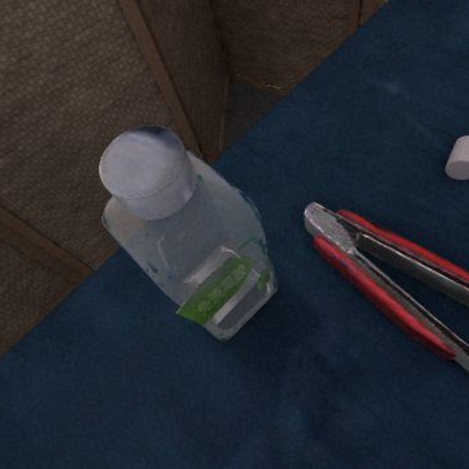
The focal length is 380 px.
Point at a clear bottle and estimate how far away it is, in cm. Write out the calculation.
Pixel: (227, 245)
Edges: (153, 282), (251, 200)
Apparent size = √((251 - 153)² + (282 - 200)²) = 128 px
Real size ≈ 5.3 cm
Depth = focal length · real size / apparent size = 380 · 5.3 / 128 = 15.7 cm
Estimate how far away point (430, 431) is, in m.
0.208
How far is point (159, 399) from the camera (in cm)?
24.1
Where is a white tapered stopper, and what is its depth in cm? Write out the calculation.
Pixel: (463, 154)
Edges: (459, 179), (467, 135)
Apparent size = √((467 - 459)² + (179 - 135)²) = 45 px
Real size ≈ 3.2 cm
Depth = focal length · real size / apparent size = 380 · 3.2 / 45 = 27.0 cm
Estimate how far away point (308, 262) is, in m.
0.265
